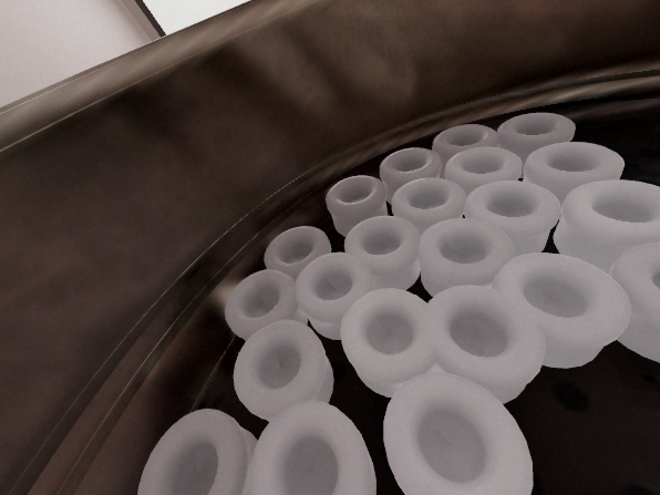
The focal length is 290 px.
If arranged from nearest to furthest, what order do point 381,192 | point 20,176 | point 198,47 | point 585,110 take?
1. point 20,176
2. point 198,47
3. point 381,192
4. point 585,110

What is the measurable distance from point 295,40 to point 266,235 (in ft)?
0.215

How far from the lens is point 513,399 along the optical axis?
0.069m

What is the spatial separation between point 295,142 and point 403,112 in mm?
54

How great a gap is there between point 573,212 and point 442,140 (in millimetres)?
56

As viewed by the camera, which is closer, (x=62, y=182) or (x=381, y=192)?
(x=62, y=182)

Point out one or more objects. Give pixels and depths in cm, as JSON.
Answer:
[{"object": "white cap", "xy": [271, 306], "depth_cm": 8.8}]

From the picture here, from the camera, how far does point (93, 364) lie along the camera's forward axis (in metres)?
0.070

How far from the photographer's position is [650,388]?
2.66 inches

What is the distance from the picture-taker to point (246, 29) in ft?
0.253

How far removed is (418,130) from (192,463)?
142 mm

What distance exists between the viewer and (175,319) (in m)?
0.085

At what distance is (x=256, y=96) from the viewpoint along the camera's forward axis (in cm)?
8.8

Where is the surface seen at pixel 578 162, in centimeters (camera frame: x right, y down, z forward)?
(8.1, -2.9, 10.1)

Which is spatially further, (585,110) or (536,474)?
(585,110)

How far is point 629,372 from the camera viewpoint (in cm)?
7.0

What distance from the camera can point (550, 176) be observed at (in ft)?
0.307

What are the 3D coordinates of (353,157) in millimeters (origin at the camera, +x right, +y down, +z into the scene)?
(9, -40, 126)
